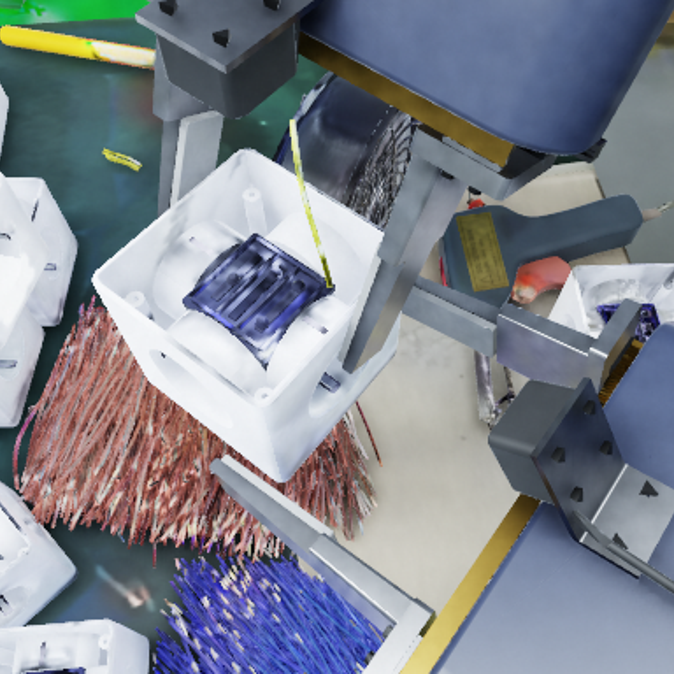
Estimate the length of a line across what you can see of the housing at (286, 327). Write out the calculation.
Actual size ≈ 9.9 cm
Edges: (179, 200), (352, 405)
Apparent size = √((352 - 179)² + (405 - 200)²) = 268 px
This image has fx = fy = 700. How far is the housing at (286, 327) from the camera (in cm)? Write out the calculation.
Depth = focal length × actual size / apparent size = 700 × 9.9 / 268 = 25.9 cm
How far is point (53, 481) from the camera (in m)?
0.427
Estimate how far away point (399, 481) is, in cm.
45.6
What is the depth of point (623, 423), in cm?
20.7
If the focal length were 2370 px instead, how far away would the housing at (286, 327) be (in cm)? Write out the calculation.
Depth = focal length × actual size / apparent size = 2370 × 9.9 / 268 = 87.5 cm
